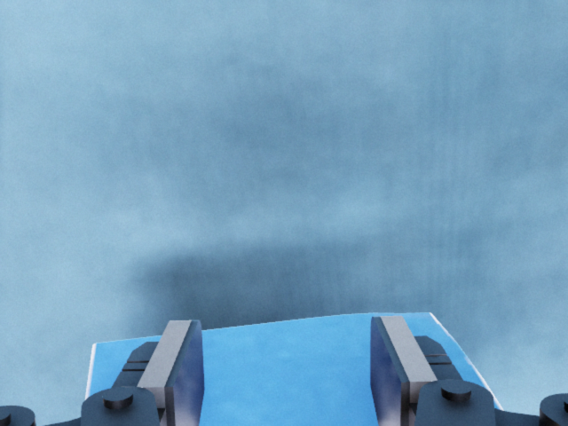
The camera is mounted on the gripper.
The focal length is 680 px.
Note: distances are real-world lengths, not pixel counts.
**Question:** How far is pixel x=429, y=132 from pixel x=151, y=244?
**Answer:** 9.3 cm.

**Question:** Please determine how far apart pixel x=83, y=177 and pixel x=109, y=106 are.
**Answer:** 2.3 cm.

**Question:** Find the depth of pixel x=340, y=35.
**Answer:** 19.2 cm.

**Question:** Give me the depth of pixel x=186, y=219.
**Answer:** 20.9 cm.

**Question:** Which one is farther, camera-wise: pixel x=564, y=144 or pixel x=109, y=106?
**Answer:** Pixel x=564, y=144.

